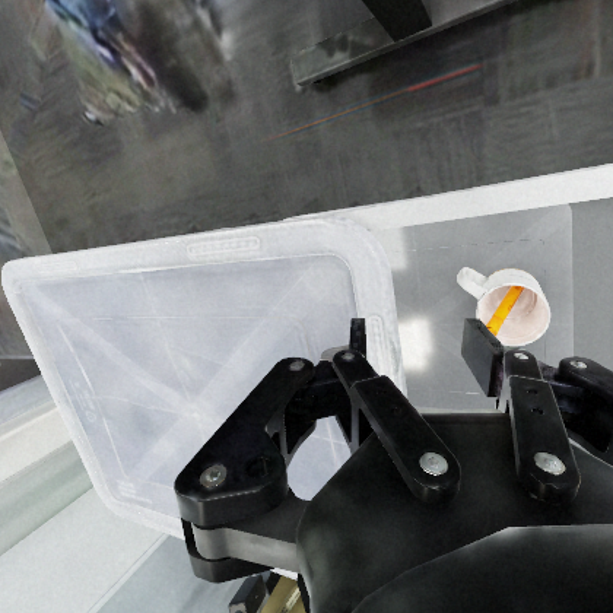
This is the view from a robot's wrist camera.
Q1. From where the camera stands, is point [416, 501] or point [167, 345] closer?
(1) point [167, 345]
(2) point [416, 501]
A1. (2) point [416, 501]

Q2. I want the one farther from the camera, point [558, 429] or point [73, 231].
(1) point [558, 429]
(2) point [73, 231]
A2. (2) point [73, 231]

Q3. Quick one: point [550, 442] nearer the lens than point [177, 99]?
(1) Yes
(2) No
A3. (1) Yes

